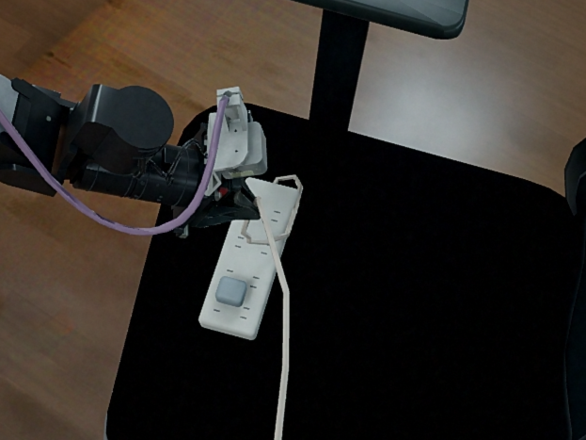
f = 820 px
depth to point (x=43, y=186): 717 mm
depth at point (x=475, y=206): 1067 mm
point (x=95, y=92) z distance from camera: 663 mm
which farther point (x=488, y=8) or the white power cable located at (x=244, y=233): Point (x=488, y=8)
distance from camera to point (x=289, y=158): 1093 mm
